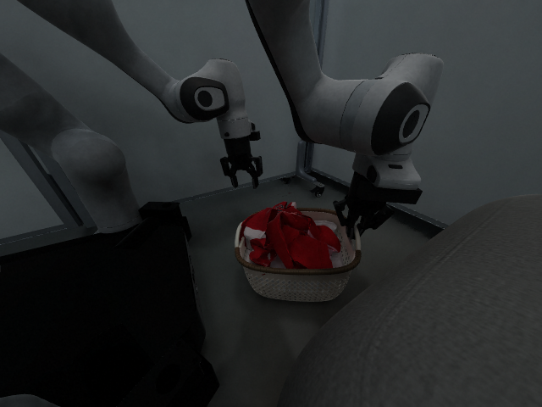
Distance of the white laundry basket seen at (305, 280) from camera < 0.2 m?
no
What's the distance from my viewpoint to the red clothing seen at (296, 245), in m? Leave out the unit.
0.413
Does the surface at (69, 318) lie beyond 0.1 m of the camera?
yes
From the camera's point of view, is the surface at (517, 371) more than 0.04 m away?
yes
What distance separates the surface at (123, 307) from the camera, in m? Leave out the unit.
0.325
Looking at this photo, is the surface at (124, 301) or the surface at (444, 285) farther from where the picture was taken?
surface at (124, 301)
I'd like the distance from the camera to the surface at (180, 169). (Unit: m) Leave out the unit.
0.712
